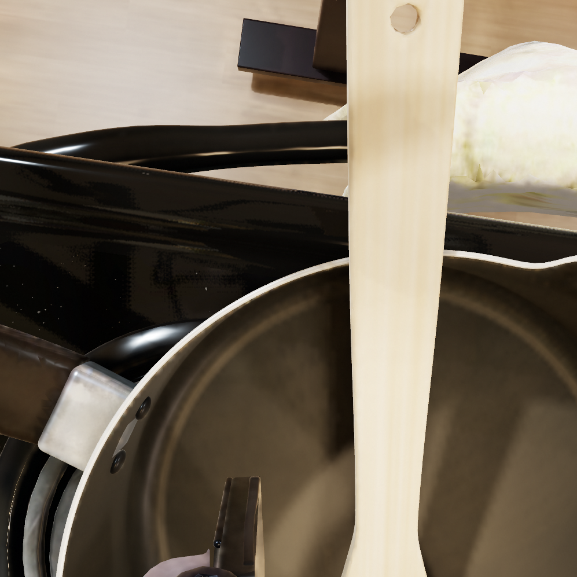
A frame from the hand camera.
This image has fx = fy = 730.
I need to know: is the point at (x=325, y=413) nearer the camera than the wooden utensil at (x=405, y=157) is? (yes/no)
no
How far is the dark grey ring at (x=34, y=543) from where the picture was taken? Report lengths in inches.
11.8
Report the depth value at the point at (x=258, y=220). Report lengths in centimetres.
30.1
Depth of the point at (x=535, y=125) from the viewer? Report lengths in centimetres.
36.3
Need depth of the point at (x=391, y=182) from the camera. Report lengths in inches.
7.3
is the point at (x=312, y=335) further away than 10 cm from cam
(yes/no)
yes
